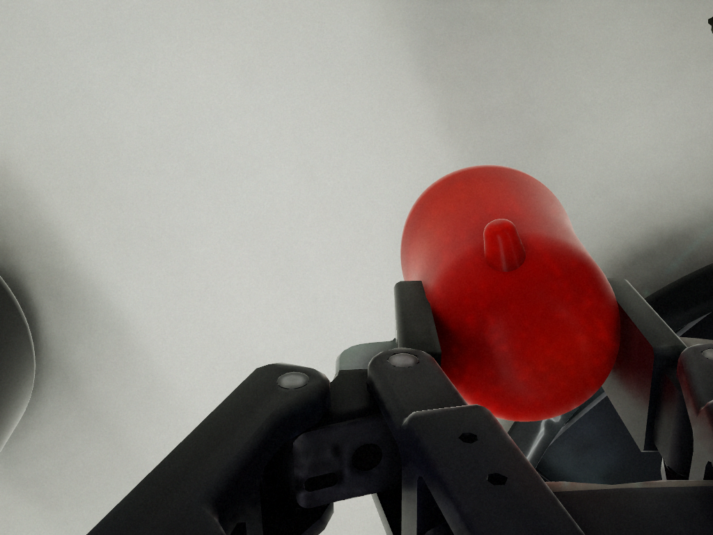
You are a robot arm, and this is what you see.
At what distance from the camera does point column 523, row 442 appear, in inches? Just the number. 10.4
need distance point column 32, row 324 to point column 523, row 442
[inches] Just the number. 7.3
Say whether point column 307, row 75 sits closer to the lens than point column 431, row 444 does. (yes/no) No
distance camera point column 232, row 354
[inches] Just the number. 11.1
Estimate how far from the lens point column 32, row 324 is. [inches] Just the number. 10.9
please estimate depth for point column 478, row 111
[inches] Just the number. 9.7
